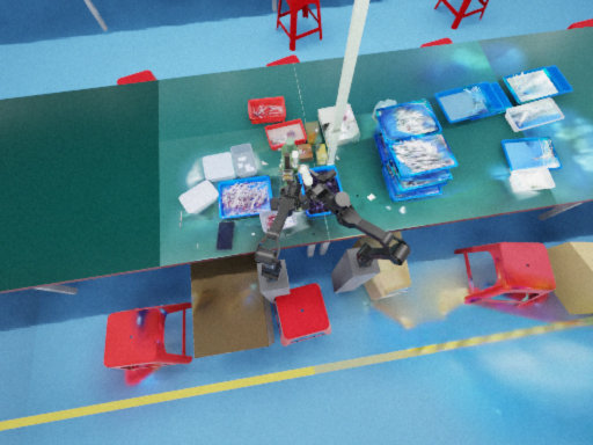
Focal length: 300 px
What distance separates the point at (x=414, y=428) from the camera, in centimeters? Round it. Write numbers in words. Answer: one hundred ninety-one centimetres
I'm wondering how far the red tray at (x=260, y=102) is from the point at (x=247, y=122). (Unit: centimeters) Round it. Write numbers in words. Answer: fourteen centimetres
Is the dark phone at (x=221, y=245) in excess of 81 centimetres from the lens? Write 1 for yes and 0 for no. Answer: 1
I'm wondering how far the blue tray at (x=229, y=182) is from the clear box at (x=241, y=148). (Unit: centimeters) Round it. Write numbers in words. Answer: twenty-two centimetres
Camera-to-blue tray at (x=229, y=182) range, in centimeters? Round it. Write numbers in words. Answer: one hundred fifty-nine centimetres
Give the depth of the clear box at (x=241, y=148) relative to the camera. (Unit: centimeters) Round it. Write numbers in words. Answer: one hundred sixty-six centimetres
